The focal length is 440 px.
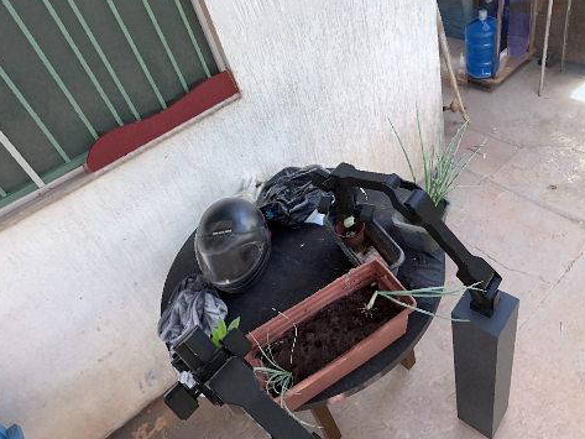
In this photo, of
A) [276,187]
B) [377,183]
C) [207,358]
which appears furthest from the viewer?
[276,187]

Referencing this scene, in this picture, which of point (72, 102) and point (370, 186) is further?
point (72, 102)

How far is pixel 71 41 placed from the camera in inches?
54.29

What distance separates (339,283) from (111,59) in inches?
40.66

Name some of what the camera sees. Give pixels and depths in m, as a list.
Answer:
- green onion seedling (366, 311): 1.215 m
- black motorcycle helmet (225, 261): 1.428 m

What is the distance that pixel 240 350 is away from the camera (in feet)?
3.201

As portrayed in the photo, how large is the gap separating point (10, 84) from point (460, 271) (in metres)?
1.384

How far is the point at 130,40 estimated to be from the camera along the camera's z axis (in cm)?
146.7

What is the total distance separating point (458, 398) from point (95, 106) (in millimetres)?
1626

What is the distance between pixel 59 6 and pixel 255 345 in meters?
1.131

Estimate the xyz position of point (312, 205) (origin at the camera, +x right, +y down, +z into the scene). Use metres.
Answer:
(0.078, -0.053, 1.599)

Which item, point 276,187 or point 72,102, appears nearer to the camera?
point 72,102

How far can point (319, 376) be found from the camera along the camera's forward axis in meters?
1.104

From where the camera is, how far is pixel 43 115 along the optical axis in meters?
1.454

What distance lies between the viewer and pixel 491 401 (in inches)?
57.25

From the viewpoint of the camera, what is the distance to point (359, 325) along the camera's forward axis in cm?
121.6

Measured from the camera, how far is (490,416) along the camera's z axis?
1537 mm

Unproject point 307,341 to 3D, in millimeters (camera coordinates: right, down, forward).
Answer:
(47, 320, 1224)
